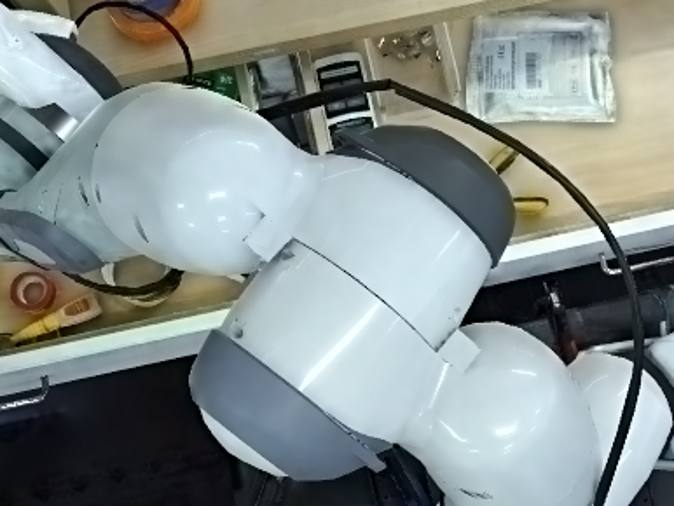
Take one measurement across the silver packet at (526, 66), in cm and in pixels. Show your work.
True span ≈ 18.4 cm
Opposite edges: (467, 66), (610, 66)
Apparent span = 610 − 467 = 143 px
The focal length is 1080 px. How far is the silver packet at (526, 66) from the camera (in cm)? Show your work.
Distance = focal length × true span / apparent span = 1080 × 18.4 / 143 = 139.0 cm
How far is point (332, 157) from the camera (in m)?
0.609
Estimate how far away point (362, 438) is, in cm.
57.7
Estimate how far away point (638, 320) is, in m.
0.644
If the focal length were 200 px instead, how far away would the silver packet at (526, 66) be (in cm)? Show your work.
Distance = focal length × true span / apparent span = 200 × 18.4 / 143 = 25.7 cm
